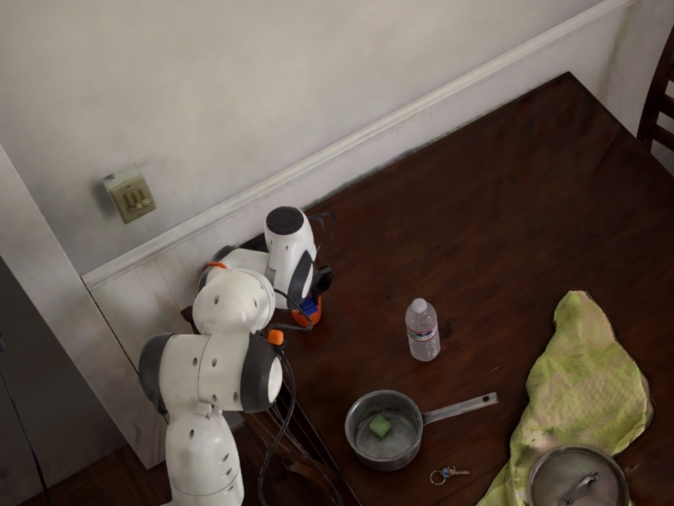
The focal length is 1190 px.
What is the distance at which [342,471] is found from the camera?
7.887ft

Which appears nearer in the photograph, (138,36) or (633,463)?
(138,36)

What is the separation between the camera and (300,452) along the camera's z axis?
2.383 metres

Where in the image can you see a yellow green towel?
(609, 406)

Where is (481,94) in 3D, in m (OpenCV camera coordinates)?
(0.337, -0.371, 2.786)

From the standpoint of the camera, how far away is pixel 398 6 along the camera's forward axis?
2428 mm

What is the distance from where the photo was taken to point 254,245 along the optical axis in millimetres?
2314

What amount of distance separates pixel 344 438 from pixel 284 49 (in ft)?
2.612

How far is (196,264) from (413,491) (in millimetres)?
738

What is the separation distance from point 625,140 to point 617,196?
158mm

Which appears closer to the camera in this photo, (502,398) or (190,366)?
(190,366)

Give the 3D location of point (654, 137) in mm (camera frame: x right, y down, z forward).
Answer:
(787, -287, 2954)

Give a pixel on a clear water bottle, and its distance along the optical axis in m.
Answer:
(427, 334), 2.410 m

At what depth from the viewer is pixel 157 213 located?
2522mm

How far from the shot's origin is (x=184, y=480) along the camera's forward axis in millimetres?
1761

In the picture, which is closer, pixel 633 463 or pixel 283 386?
pixel 633 463

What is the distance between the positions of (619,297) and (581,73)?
0.672 metres

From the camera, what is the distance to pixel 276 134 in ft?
8.303

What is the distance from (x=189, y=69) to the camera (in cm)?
226.2

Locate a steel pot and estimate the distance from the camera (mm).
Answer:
[404,441], 2417 mm
